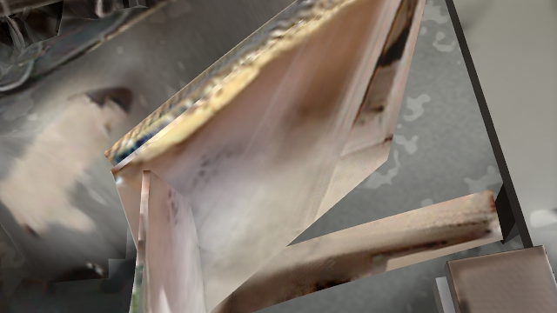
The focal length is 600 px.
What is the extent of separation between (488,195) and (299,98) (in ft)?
0.419

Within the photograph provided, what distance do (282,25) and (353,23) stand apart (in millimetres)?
41

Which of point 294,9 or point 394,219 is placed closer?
point 294,9

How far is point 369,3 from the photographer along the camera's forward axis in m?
0.301

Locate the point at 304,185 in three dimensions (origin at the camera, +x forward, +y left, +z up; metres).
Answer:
(0.332, -0.014, -0.016)

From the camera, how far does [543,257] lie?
1.003ft

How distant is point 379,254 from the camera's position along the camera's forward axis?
362mm

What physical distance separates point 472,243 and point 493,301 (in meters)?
0.051

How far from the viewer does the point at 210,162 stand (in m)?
0.284

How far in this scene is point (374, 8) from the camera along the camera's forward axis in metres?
0.305

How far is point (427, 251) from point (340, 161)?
2.99 inches

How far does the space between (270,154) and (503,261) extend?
0.131 meters

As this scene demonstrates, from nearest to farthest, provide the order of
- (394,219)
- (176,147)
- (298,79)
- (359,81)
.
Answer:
(176,147) → (298,79) → (359,81) → (394,219)

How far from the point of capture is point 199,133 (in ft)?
0.892

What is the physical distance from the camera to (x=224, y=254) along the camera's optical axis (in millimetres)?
321

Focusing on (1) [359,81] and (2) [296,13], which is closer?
(2) [296,13]

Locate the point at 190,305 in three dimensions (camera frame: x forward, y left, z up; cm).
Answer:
(29.7, 4.4, -7.4)

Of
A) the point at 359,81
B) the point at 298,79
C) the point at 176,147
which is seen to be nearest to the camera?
the point at 176,147

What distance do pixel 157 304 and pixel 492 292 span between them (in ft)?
0.554

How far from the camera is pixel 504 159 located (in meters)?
0.353

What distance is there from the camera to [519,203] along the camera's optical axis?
0.339 m

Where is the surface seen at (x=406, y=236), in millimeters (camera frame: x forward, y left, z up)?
(358, -76, -47)

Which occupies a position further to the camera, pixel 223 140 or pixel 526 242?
pixel 526 242
